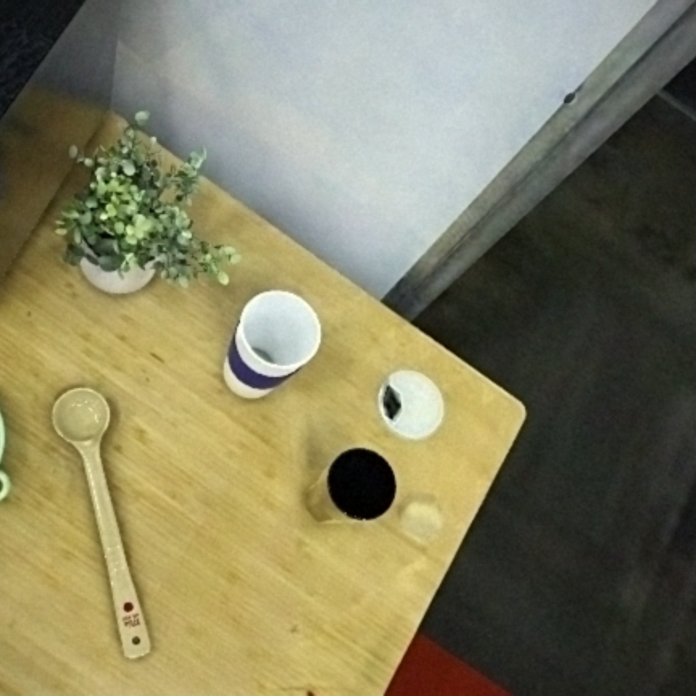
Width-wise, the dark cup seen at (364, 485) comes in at 7.7 centimeters.
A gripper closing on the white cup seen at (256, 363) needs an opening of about 8.6 centimeters.
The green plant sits 82.8 centimeters from the camera.
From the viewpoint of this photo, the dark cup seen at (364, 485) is 91.6 centimeters away.
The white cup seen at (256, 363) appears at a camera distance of 84.6 centimeters.
